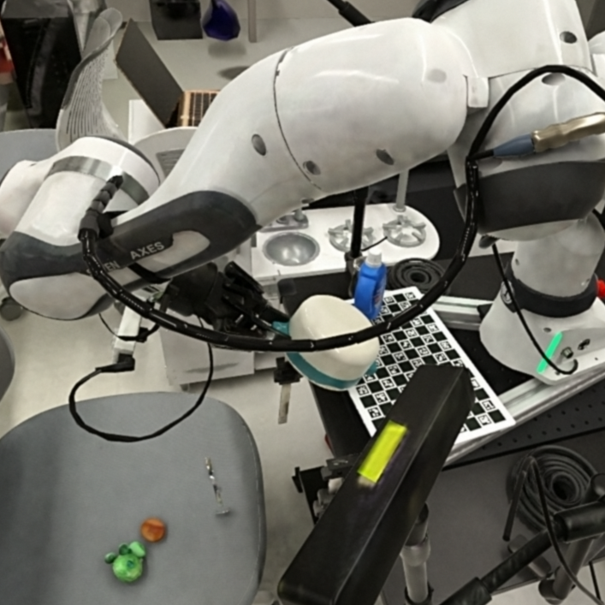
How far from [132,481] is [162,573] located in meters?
0.178

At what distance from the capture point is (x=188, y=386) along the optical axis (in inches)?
73.54

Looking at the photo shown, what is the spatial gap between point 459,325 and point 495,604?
84.5 centimetres

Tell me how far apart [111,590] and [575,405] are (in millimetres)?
752

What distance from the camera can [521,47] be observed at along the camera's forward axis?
0.371m

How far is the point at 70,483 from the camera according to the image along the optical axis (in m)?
1.037

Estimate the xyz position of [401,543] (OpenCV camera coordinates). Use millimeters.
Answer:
(51, 124, 299)

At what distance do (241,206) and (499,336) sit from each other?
0.567 meters

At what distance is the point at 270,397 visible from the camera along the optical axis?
186.7cm

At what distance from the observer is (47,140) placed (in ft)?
6.848

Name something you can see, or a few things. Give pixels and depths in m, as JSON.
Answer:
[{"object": "blue bottle", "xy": [365, 296], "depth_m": 0.868}, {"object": "laptop", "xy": [142, 60], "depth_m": 1.338}, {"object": "bumpy green toy", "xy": [131, 570], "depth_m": 0.893}]

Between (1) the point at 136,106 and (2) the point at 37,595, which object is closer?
(2) the point at 37,595

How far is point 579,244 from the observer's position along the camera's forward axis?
71.5 cm

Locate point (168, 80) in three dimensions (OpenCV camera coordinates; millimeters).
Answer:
(-329, -551, 1451)

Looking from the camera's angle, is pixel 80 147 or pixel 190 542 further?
pixel 190 542

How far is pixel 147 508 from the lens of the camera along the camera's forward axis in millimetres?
998

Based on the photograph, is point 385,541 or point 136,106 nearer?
point 385,541

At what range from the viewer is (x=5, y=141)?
6.756 ft
